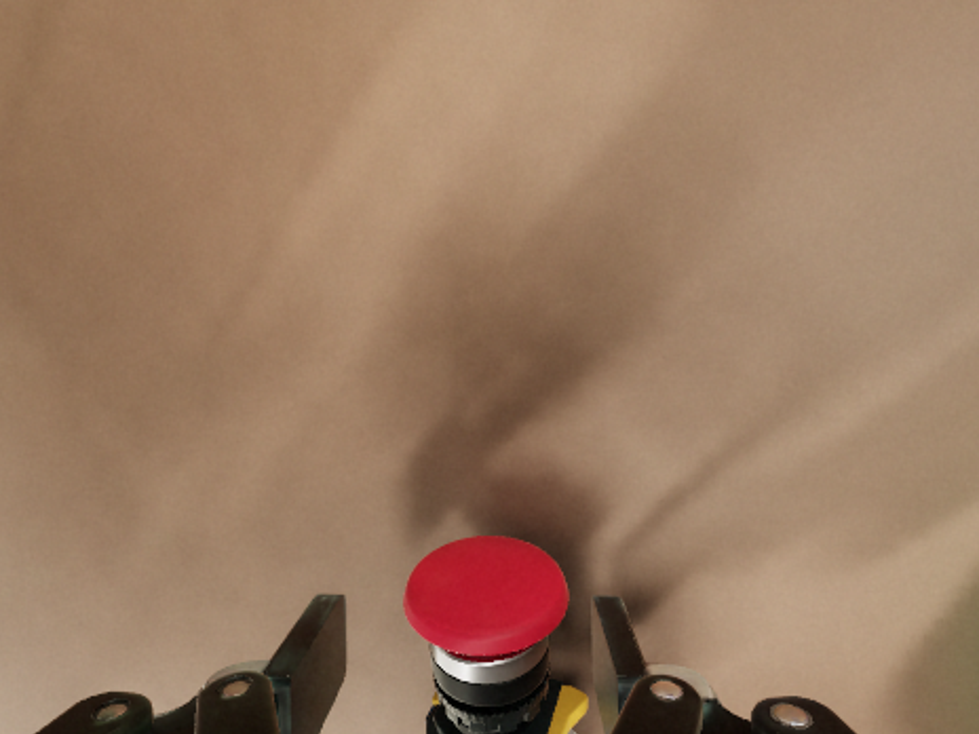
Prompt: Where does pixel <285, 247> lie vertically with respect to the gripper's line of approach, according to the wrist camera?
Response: Looking through the wrist camera, the vertical separation between the gripper's forward line and pixel <285, 247> is 9.7 cm up.

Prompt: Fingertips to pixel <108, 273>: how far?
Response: Right now, pixel <108, 273> is 15.2 cm from the gripper tips.

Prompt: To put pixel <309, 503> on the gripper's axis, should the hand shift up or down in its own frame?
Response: In the gripper's own frame, the vertical direction toward pixel <309, 503> is up.

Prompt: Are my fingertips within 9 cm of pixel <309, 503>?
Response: Yes

